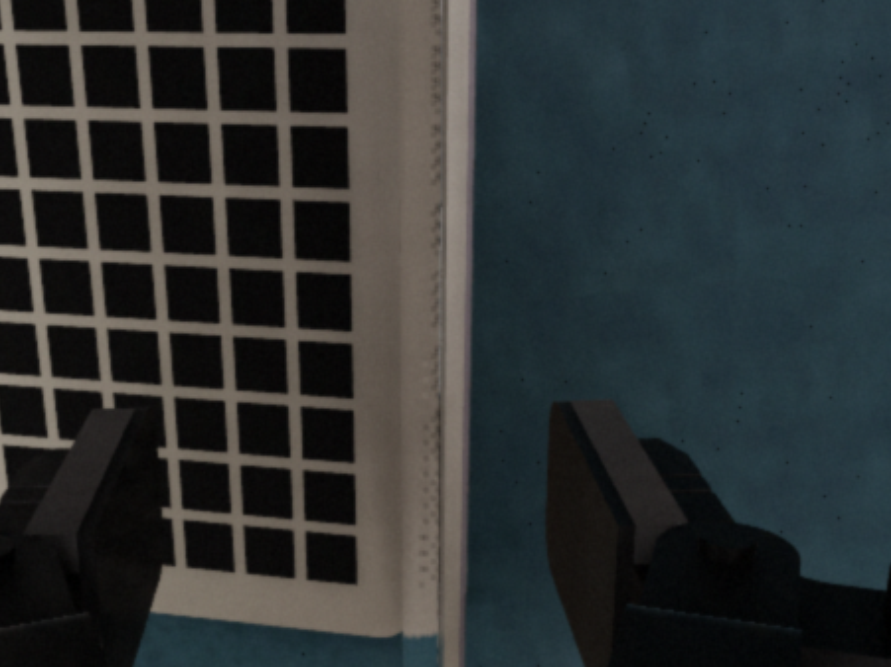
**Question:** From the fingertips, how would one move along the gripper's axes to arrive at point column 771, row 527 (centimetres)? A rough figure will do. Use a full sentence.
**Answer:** Move the gripper 12 cm right, 9 cm down and 18 cm forward.

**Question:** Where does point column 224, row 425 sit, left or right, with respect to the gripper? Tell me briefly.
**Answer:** Confirmed: left.

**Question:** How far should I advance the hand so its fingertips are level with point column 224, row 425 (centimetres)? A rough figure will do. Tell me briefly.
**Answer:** About 20 cm, forward only.

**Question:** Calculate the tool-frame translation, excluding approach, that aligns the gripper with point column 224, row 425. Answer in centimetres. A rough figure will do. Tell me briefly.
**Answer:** Move 3 cm left and 7 cm down.

